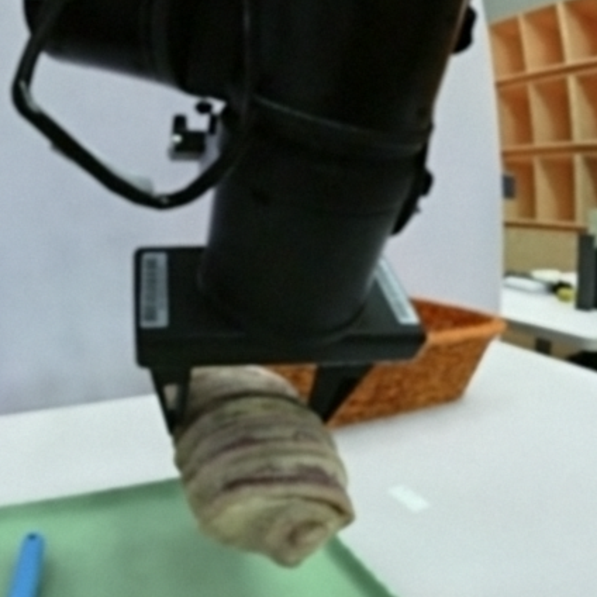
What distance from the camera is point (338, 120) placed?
115mm

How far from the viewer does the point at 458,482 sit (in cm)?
35.7

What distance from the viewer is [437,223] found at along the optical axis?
0.710 metres

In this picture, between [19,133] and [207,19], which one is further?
[19,133]

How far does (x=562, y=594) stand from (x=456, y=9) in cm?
28.0

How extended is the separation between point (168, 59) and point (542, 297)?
49.35 inches

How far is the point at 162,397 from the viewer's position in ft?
0.634

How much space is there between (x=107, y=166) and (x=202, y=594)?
225 mm

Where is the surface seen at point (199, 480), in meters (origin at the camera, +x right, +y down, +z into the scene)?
(-0.036, 0.068, 0.176)

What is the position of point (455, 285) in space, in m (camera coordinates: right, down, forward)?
(0.235, -0.023, 0.737)

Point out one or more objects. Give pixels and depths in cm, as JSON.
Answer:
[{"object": "brown striped bread", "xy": [261, 456], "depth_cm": 17.6}]

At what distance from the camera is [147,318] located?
0.156 metres

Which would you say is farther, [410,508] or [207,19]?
[410,508]

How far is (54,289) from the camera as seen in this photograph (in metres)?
0.497

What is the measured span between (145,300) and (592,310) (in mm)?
1101

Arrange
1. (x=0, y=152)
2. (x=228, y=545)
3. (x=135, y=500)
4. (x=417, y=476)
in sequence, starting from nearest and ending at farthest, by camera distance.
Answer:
1. (x=228, y=545)
2. (x=135, y=500)
3. (x=417, y=476)
4. (x=0, y=152)

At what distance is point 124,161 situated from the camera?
0.515m

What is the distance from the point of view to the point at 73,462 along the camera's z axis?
1.271 ft
